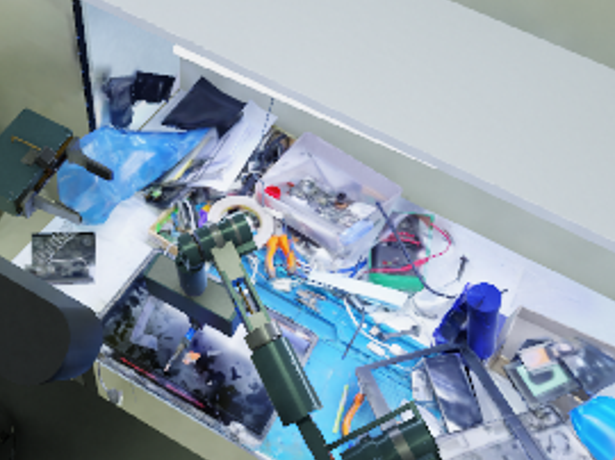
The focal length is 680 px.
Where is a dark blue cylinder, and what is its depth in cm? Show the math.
Location: (470, 304)
Endpoints: (449, 309), (500, 329)
Span in the image = sqrt((500 - 449)^2 + (329 - 309)^2) = 55 px
Physical span ≈ 8.6 cm
Depth = focal length * physical span / span in the image = 680 * 8.6 / 55 = 106.3 cm
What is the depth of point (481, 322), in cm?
108.1
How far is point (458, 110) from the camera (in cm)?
90.4
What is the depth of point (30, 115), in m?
1.027
